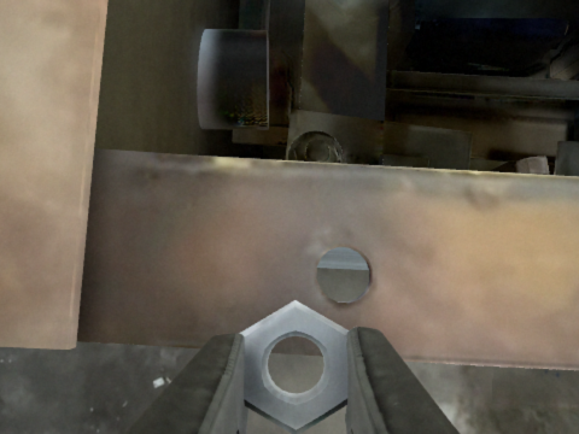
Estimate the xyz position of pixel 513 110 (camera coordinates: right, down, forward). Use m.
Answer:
(0.143, -0.068, 0.371)

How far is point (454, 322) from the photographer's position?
0.114m

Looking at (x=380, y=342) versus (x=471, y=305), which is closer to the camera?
(x=380, y=342)

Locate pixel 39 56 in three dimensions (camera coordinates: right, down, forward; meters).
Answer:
(-0.048, -0.031, 0.113)

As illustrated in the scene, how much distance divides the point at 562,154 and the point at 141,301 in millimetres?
246

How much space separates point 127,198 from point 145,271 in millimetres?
15

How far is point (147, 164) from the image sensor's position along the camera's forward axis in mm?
117

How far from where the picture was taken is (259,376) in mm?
88

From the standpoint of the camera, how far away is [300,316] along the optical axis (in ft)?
0.294

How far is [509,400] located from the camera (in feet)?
3.471

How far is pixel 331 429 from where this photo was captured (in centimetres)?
105.7

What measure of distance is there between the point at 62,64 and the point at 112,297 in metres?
0.046

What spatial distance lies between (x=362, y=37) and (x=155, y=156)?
8.19 inches

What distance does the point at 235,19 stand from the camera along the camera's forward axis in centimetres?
43.7

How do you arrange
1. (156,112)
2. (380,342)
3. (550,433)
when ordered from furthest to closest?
(550,433), (156,112), (380,342)

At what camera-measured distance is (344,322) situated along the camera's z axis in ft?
0.374

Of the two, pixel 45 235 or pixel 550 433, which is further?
pixel 550 433
